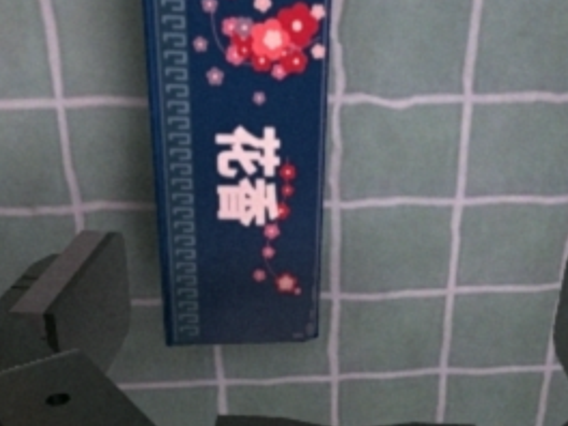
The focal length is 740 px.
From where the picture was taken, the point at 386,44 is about 26 cm away.
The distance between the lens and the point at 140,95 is 27 cm.
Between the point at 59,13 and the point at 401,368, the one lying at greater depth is the point at 401,368.
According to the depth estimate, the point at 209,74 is 23 cm from the camera.
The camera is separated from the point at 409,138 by 28 cm.
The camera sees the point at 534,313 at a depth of 30 cm.
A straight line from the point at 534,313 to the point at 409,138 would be 10 cm long.
